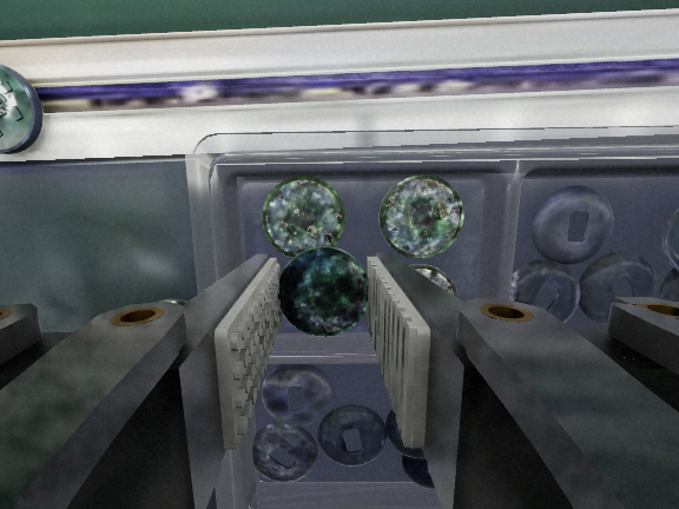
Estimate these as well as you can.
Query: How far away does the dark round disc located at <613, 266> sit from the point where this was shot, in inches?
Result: approx. 4.8 in
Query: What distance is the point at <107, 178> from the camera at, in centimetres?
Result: approx. 11.3 cm
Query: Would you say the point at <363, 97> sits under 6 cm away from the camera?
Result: nope
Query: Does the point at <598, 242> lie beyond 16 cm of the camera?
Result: nope
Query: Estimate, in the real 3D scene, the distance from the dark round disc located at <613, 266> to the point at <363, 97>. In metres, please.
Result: approx. 0.107 m
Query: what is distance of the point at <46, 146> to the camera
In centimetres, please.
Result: approx. 10.8 cm
